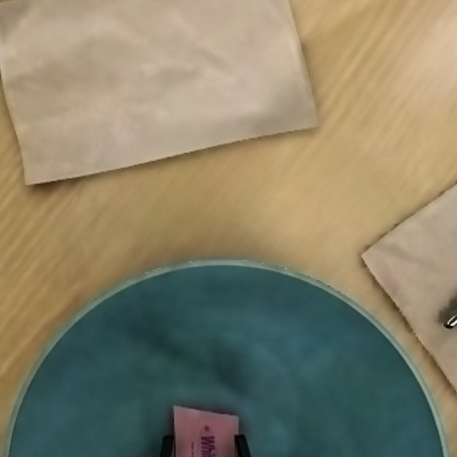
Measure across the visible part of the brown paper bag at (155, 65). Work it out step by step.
Physical size ≈ 16.7 cm
Edge pixels: (5, 96), (298, 37)
Size in pixels = √((298 − 5)² + (96 − 37)²) = 299 px
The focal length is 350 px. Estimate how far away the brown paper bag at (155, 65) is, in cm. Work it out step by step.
Depth = focal length × physical size ÷ size in pixels = 350 × 16.7 ÷ 299 = 19.5 cm
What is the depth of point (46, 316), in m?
0.20
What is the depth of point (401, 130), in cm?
19.9
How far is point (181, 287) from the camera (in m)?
0.17
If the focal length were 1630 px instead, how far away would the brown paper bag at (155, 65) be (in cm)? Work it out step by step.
Depth = focal length × physical size ÷ size in pixels = 1630 × 16.7 ÷ 299 = 91.0 cm
